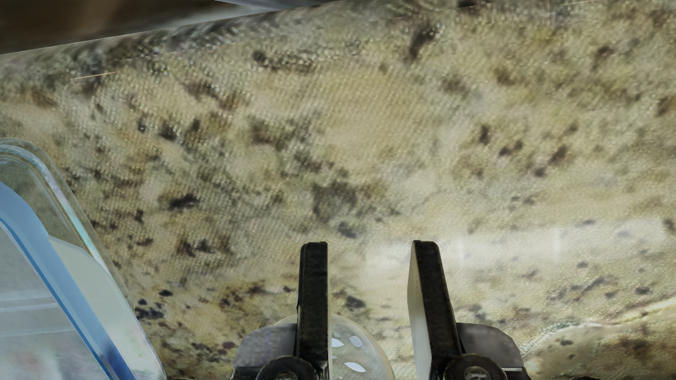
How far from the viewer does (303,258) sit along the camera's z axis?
134mm

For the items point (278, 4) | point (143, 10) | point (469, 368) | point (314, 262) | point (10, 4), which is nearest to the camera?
point (469, 368)

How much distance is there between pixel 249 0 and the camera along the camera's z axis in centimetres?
29.3

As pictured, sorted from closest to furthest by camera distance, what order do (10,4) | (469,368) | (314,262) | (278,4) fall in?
(469,368)
(314,262)
(278,4)
(10,4)

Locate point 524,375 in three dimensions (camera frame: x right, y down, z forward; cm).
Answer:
(3.7, 3.7, 10.7)

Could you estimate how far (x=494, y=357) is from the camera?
111 mm

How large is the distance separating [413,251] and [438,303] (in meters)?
0.020

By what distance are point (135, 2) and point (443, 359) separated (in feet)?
1.044

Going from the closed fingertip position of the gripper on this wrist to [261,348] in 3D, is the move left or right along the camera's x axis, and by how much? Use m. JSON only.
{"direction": "left", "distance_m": 0.025}

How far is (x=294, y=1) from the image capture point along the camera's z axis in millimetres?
289

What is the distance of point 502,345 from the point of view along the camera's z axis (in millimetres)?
113

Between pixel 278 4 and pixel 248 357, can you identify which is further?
pixel 278 4

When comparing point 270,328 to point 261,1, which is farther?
point 261,1

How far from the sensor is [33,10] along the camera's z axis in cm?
37.1

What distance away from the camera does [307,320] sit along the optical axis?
11.6 cm

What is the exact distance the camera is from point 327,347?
0.363ft

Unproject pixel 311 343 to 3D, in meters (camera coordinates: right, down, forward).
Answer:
(-0.005, 0.031, 0.111)

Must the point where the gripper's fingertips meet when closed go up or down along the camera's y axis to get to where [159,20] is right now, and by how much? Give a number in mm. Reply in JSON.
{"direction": "up", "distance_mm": 116}

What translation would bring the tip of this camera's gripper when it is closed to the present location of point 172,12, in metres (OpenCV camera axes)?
(-0.105, -0.124, 0.172)

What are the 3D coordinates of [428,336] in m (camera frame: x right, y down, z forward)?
(0.019, 0.030, 0.113)

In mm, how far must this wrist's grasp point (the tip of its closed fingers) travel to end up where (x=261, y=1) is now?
197

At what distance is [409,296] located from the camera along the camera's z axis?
144mm

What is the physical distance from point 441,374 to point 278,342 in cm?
3.4

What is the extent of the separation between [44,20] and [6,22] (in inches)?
1.35

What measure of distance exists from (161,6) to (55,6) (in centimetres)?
9.5

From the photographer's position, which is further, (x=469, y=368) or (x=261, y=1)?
(x=261, y=1)

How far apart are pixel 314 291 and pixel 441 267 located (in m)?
0.031
